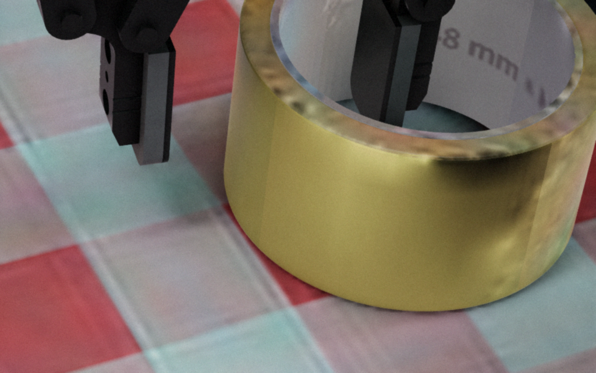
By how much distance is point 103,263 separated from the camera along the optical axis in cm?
54.9

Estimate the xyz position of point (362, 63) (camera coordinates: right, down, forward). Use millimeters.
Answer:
(16, -31, 555)

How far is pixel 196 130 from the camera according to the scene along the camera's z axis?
1.938 feet

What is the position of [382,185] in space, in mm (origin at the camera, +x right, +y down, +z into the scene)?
(20, 0, 520)

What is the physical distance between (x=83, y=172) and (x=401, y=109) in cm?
8.8

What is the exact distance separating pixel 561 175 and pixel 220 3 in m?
0.141

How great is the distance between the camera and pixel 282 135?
0.529 metres

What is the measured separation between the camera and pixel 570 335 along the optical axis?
54.7cm

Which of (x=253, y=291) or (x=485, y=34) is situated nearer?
(x=253, y=291)

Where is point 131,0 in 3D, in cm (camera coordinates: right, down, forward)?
(-3.8, -4.3, 50.1)

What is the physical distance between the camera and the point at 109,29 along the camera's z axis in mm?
508

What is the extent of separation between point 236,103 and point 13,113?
72 mm

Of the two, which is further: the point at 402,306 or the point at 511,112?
the point at 511,112

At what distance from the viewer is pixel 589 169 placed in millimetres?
596

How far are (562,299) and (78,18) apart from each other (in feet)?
0.486

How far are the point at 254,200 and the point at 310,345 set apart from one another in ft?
0.134

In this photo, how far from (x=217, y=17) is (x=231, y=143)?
0.079 metres

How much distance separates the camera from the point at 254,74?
1.744 feet

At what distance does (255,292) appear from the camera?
547mm

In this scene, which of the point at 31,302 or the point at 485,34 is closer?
the point at 31,302

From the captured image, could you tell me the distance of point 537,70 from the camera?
0.577 meters
